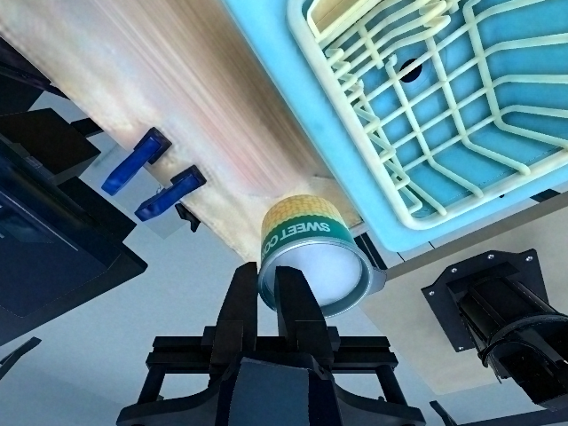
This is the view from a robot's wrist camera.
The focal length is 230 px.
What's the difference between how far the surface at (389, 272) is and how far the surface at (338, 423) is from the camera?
My estimate is 13.8 in.

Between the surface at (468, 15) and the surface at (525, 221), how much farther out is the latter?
7.3 in.

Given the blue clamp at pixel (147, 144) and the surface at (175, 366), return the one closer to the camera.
The surface at (175, 366).

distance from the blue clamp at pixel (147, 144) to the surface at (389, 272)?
Close to 15.7 in.

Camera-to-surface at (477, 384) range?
Roughly 23.8 in.

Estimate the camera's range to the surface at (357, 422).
Around 3.1 in.

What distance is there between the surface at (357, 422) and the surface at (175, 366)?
It's about 2.7 in.

